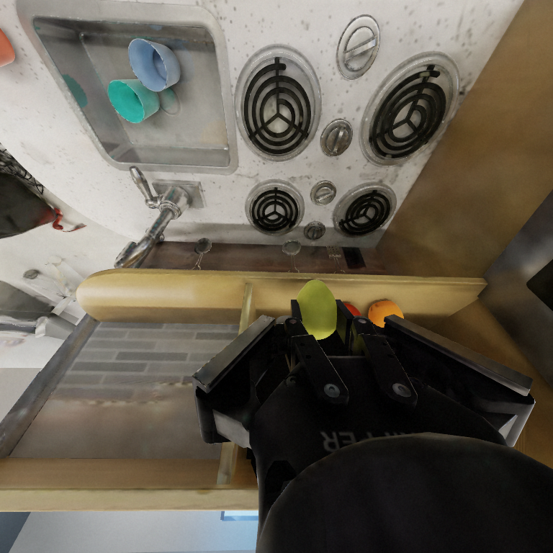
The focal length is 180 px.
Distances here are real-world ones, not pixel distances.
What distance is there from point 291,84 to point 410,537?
38.8 centimetres

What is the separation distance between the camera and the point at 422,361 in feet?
0.315

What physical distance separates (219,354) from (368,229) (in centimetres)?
46.7

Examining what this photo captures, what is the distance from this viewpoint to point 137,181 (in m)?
0.320

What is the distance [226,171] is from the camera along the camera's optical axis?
1.164 feet

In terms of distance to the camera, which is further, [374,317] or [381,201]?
[381,201]

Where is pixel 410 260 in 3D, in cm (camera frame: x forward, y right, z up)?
(37.2, 27.4, 3.3)

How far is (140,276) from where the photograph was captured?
21.7 cm

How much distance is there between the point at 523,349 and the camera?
197 mm

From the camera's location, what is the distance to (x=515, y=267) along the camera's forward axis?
186 millimetres

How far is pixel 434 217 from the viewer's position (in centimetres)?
32.0

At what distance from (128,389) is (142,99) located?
0.433 m

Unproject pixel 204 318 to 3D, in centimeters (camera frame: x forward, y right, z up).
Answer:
(30.2, -11.9, -7.0)

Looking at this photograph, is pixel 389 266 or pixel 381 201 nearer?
pixel 381 201

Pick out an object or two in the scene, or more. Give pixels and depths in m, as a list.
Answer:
- stove knob (358, 52): 0.228 m
- teal cup (124, 99): 0.302 m
- faucet (146, 243): 0.280 m
- blue cup (158, 63): 0.291 m

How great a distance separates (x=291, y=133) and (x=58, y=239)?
1727 mm

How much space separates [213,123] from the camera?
0.351 metres

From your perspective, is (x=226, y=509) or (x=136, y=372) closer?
(x=226, y=509)
